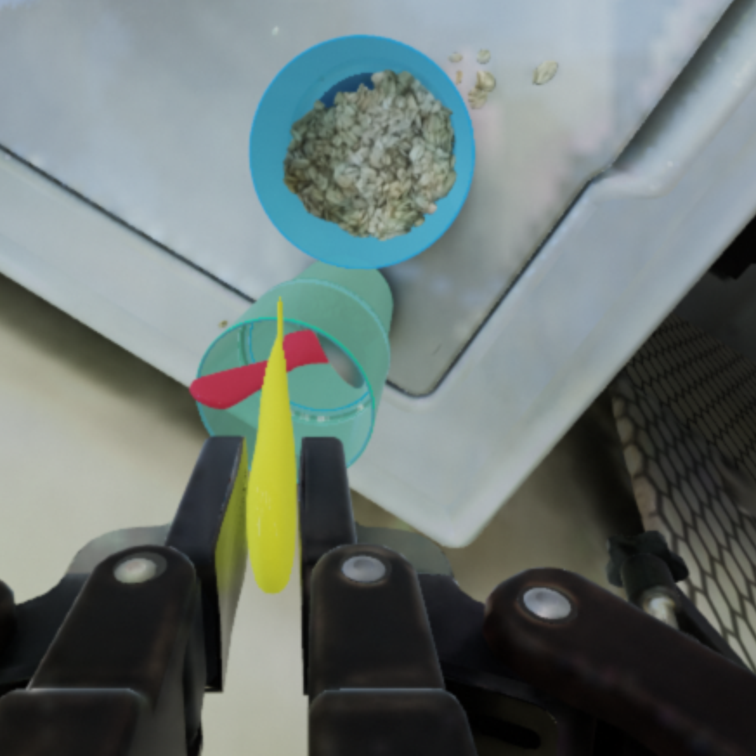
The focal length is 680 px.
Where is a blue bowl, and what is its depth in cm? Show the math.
Position in the image: (316, 75)
Opposite edges: (362, 35), (362, 268)
Size in pixels = 268 - 35 = 233 px
Physical size: about 12.0 cm
Depth = focal length * physical size / size in pixels = 680 * 12.0 / 233 = 35.0 cm
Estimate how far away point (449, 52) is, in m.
0.367
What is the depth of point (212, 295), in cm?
46.2
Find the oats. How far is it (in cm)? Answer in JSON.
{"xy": [406, 207], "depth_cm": 38.5}
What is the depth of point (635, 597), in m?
0.337
